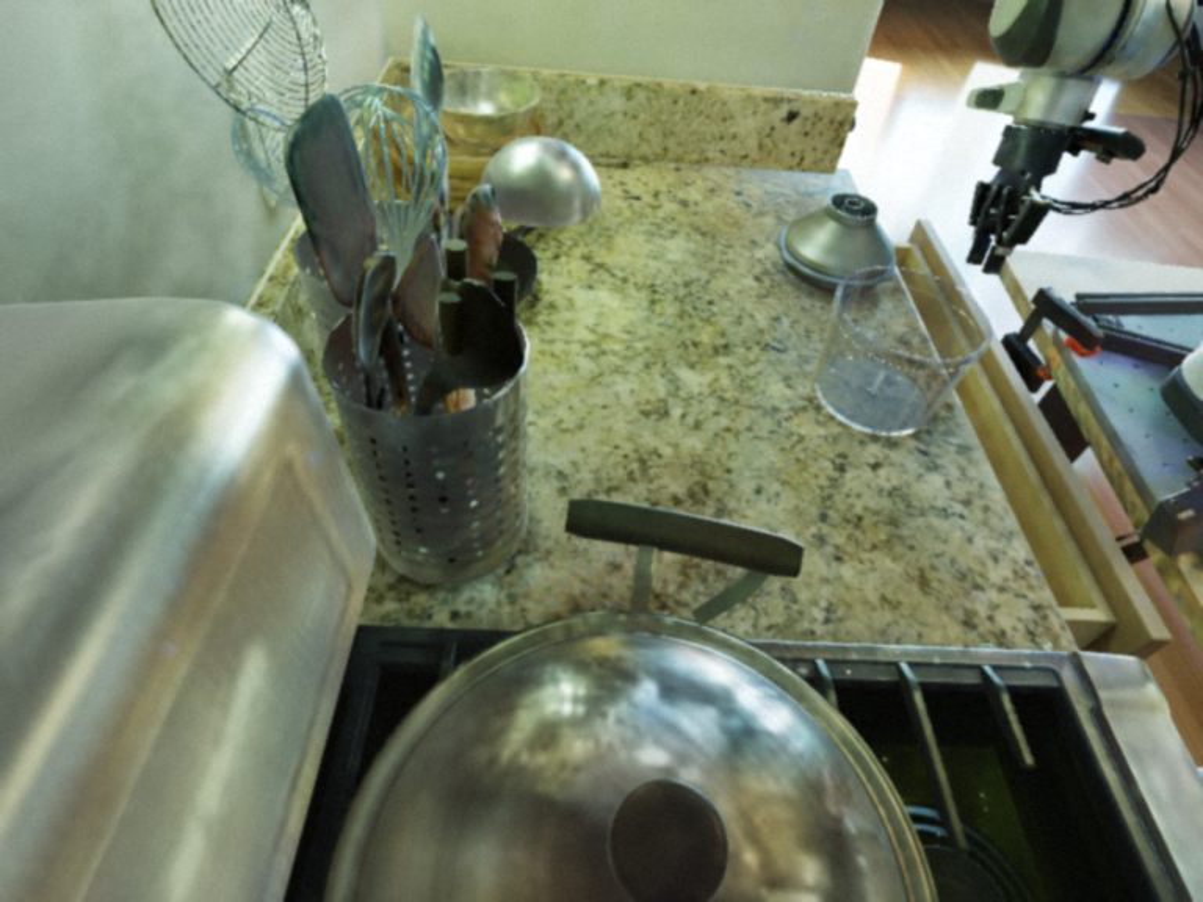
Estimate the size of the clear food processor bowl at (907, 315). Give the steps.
Real size: about 16.1 cm
Opposite edges: (874, 433), (927, 274)
Size in pixels = sqrt((927 - 874)^2 + (433 - 274)^2) = 168 px
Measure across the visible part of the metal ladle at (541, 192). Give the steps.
Real size: about 6.3 cm
Opposite edges: (541, 136), (541, 227)
Size in pixels = 227 - 136 = 91 px
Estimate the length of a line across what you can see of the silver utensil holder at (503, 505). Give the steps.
Real size: about 11.3 cm
Opposite edges: (349, 448), (527, 449)
Size in pixels = sqrt((527 - 349)^2 + (449 - 448)^2) = 178 px
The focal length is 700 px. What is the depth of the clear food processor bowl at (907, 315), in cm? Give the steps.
Distance = focal length * real size / size in pixels = 700 * 16.1 / 168 = 67.1 cm
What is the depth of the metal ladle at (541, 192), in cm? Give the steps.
Distance = focal length * real size / size in pixels = 700 * 6.3 / 91 = 48.5 cm
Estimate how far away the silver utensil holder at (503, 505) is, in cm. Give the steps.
Distance = focal length * real size / size in pixels = 700 * 11.3 / 178 = 44.4 cm
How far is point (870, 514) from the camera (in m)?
0.597
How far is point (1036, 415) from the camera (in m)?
0.761
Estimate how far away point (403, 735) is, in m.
0.349
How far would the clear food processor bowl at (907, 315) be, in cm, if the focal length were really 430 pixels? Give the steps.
Distance = focal length * real size / size in pixels = 430 * 16.1 / 168 = 41.2 cm
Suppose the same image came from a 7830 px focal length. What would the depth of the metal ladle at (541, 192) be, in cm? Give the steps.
Distance = focal length * real size / size in pixels = 7830 * 6.3 / 91 = 542.1 cm
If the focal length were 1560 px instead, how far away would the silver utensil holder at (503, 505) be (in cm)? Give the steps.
Distance = focal length * real size / size in pixels = 1560 * 11.3 / 178 = 99.0 cm
